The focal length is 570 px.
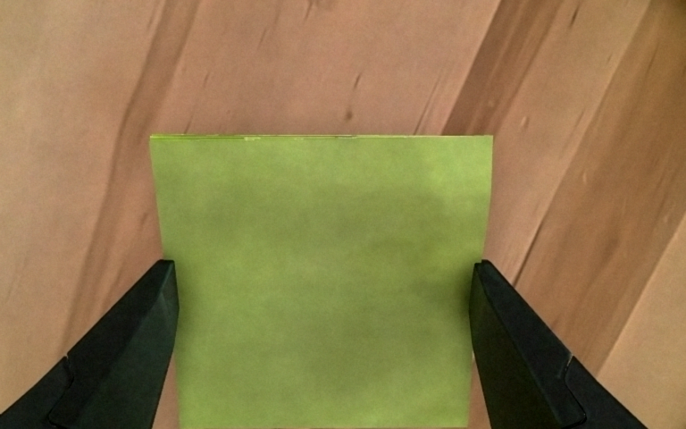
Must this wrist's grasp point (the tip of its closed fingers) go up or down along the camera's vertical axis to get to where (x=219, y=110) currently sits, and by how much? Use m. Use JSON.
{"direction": "up", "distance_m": 0.050}

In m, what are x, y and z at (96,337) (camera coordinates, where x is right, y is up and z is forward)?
(-0.049, -0.024, 0.113)

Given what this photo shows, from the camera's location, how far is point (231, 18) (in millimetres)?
180

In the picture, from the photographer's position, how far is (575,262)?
19.6 cm

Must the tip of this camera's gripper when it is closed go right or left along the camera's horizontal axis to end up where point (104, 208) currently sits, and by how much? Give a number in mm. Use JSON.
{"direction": "left", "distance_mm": 76}

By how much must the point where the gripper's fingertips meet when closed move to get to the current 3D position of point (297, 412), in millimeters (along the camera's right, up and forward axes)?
(-7, -37, 6)

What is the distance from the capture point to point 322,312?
0.462ft

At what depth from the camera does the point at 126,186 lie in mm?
191

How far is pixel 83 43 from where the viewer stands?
18.2 centimetres

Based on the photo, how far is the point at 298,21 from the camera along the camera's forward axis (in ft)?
0.59

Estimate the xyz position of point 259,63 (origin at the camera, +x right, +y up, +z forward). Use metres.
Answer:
(-0.027, 0.049, 0.183)

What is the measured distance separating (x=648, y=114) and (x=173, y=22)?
15.7 centimetres

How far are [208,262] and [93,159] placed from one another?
79 millimetres

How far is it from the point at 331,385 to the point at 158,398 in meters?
0.04

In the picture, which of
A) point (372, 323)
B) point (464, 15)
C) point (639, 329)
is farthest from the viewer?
point (639, 329)

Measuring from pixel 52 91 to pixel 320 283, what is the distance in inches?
4.55

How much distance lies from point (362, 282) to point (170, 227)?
48 millimetres

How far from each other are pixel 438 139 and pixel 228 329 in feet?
0.23

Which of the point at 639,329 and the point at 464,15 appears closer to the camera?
the point at 464,15

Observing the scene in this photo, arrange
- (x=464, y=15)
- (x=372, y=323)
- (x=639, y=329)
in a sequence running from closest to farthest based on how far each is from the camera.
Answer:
1. (x=372, y=323)
2. (x=464, y=15)
3. (x=639, y=329)

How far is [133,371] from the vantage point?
0.12m

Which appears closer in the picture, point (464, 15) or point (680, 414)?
point (464, 15)

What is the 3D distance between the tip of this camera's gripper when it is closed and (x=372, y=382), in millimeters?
31

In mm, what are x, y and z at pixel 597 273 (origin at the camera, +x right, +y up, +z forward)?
(88, -21, 197)

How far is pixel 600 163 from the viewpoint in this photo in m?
0.19

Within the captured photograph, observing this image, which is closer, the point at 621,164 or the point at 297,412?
the point at 297,412

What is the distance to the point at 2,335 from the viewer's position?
20.1 cm
